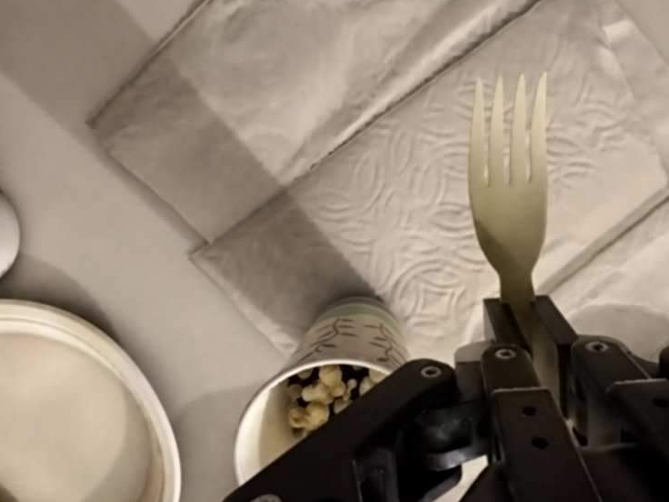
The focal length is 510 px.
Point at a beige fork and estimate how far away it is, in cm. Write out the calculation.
Position in the image: (523, 224)
Edges: (472, 217), (547, 217)
Span in pixels = 547 - 472 = 75 px
True span ≈ 2.4 cm
Depth = focal length × true span / span in pixels = 510 × 2.4 / 75 = 16.3 cm
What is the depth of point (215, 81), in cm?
29.7
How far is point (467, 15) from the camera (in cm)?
29.6
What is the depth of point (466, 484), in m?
0.346
